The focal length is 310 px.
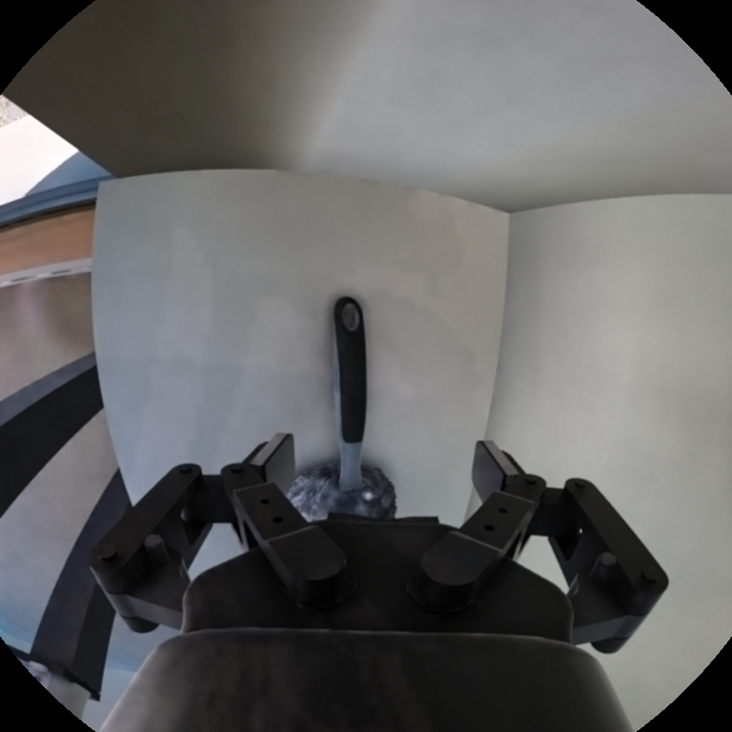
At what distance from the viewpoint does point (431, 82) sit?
9.5 centimetres

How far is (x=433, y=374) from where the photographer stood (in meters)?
0.304

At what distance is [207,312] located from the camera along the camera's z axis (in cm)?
22.4

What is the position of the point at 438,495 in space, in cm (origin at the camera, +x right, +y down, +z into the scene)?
(8.8, 15.7, 35.1)

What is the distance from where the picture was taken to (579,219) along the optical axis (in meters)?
0.205

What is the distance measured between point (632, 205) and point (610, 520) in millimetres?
230

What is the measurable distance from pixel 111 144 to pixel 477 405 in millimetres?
402

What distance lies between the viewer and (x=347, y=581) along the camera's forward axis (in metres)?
0.053

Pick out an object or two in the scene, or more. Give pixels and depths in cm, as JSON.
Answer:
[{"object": "grey duster", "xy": [362, 489], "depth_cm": 26.7}]

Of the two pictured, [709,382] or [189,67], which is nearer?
[189,67]

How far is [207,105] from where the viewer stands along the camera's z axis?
10.5 centimetres

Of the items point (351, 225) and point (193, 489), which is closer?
point (193, 489)

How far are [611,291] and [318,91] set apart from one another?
0.239 m

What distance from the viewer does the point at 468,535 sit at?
0.201 feet

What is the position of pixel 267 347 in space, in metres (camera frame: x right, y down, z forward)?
(-0.080, -0.015, 0.247)

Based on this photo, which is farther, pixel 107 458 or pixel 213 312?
pixel 107 458

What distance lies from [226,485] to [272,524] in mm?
33

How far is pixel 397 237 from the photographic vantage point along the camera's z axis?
25.8 centimetres
